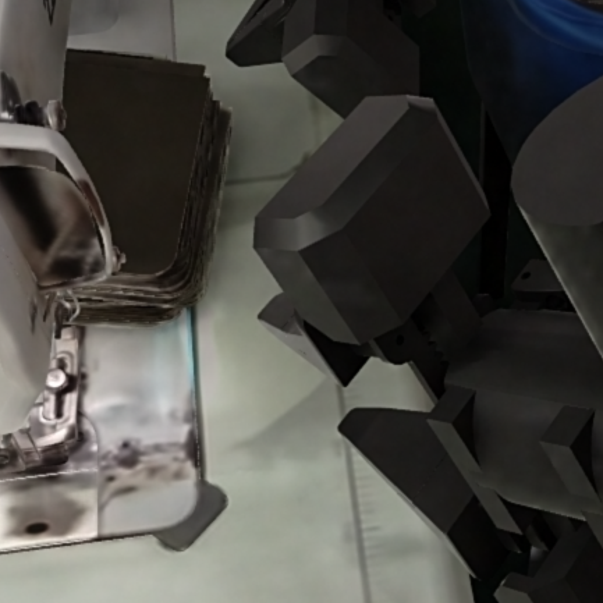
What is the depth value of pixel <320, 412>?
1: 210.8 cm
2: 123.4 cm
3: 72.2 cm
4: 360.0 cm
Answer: 3
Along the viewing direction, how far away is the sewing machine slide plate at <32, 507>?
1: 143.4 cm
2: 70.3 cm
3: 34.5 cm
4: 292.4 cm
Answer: 2
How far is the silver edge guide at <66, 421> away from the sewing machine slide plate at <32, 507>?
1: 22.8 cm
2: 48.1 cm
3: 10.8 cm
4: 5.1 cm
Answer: 4
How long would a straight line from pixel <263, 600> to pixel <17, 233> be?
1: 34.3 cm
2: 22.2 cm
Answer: 2
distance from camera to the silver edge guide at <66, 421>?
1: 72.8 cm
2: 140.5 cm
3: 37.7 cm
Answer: 1
